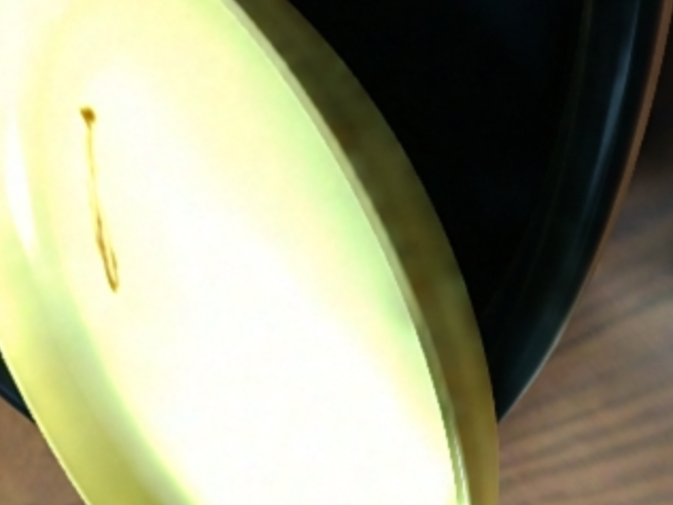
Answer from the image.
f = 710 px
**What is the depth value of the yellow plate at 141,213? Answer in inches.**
7 inches

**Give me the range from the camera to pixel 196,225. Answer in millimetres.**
163 millimetres

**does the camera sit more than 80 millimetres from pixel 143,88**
yes

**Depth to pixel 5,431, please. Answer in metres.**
0.42 metres

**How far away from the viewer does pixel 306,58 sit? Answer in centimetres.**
10 centimetres

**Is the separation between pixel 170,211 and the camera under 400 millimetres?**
yes

